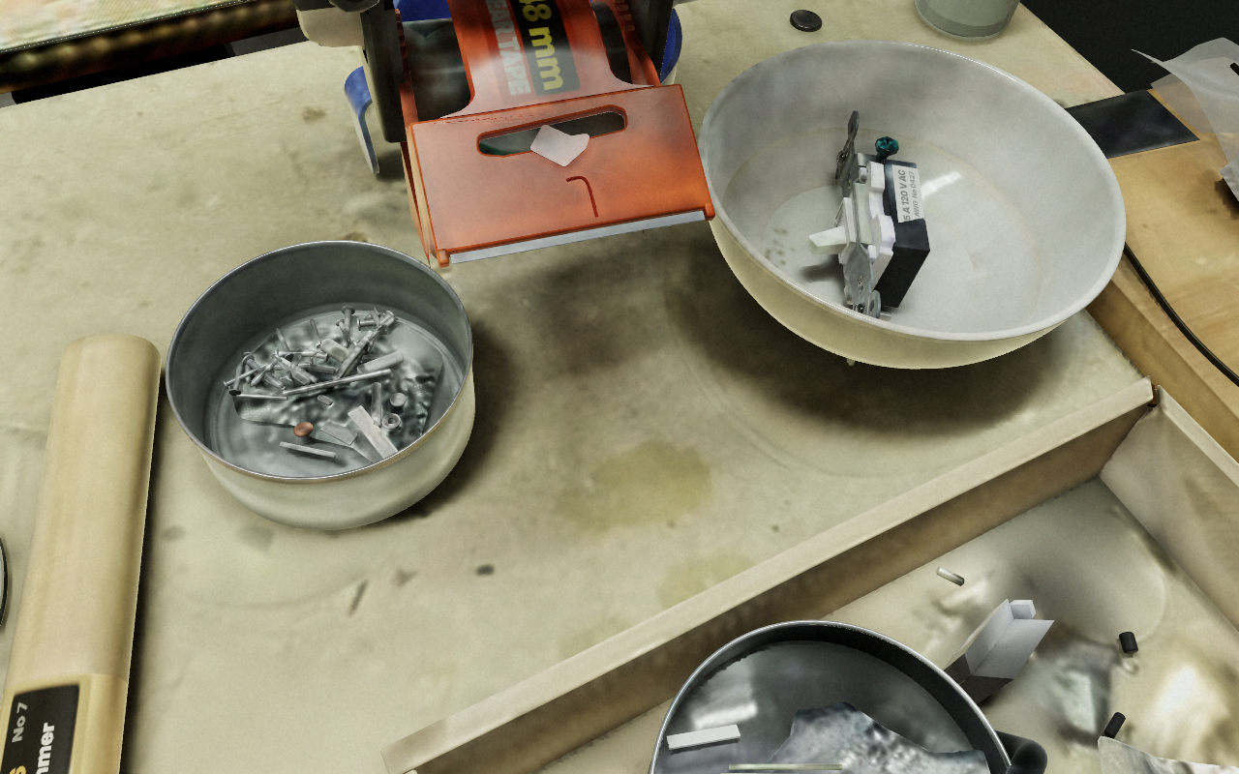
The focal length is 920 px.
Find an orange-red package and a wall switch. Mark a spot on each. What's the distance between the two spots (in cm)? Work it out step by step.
Orange-red package: pixel (571, 81), depth ≈ 19.2 cm
Wall switch: pixel (885, 201), depth ≈ 32.3 cm
Difference across the image ≈ 10.4 cm
Depth difference = 32.3 - 19.2 = 13.1 cm
Distance = √(difference across the image² + depth difference²) = √(10.4² + 13.1²) = 16.7 cm
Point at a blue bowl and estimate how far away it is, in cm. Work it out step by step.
Pixel: (358, 88)
Edges: (351, 72), (379, 173)
Span in pixels = √((379 - 351)² + (173 - 72)²) = 105 px
True span ≈ 3.7 cm
Depth = focal length × true span / span in pixels = 920 × 3.7 / 105 = 32.4 cm
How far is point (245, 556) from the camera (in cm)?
26.4
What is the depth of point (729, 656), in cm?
23.0
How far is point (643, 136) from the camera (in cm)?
19.2
